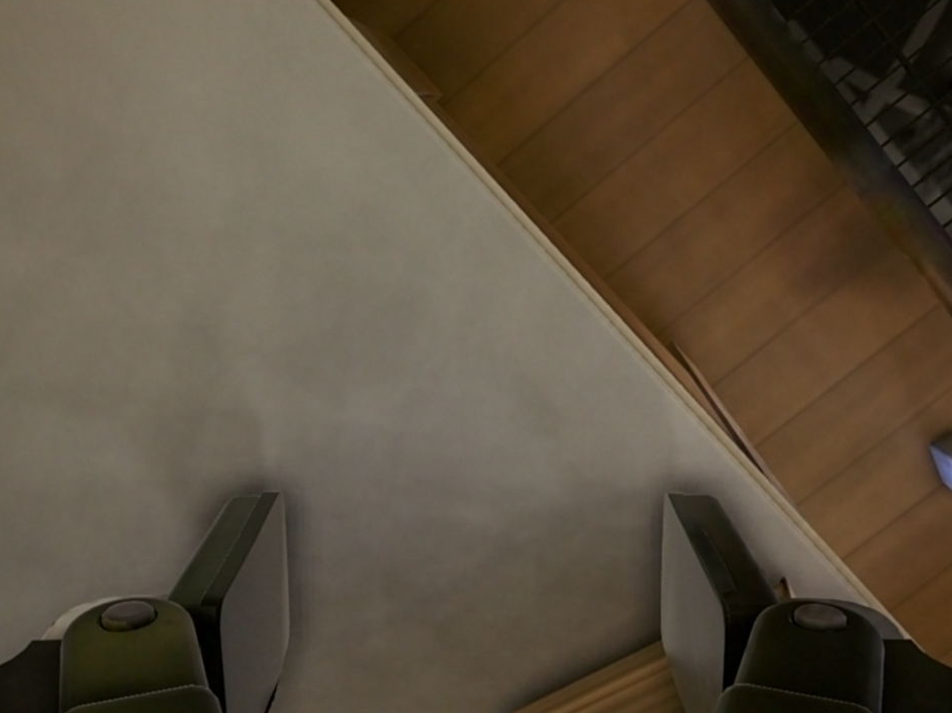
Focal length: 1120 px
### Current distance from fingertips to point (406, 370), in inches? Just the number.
1.1

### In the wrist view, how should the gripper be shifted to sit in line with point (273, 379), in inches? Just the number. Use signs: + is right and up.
[-1.1, 0.9]

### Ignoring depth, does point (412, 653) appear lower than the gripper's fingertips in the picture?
yes

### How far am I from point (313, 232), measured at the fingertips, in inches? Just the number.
1.9

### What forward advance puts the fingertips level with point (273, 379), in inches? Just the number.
0.2

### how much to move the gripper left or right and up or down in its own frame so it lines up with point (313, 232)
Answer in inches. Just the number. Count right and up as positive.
[-0.9, 1.7]

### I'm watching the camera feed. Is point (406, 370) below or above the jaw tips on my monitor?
above

